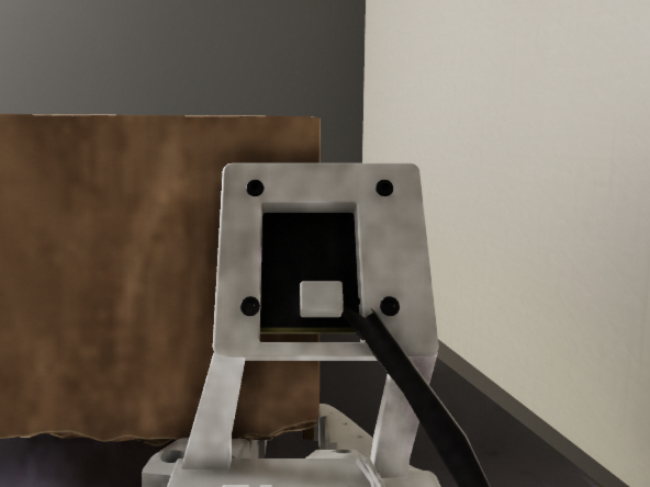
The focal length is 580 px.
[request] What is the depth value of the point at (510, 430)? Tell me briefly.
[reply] 11.4 inches from the camera.
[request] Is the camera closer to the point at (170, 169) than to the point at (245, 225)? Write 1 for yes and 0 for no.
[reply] 0
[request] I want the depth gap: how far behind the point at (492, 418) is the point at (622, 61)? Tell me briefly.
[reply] Close to 41.5 inches.
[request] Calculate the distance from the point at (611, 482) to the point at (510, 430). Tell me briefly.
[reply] About 56.0 inches.
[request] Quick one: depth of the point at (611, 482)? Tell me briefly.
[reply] About 58.8 inches from the camera.
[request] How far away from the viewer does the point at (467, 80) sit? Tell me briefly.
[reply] About 77.0 inches.
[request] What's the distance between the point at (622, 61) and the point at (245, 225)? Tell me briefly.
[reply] Close to 58.1 inches.
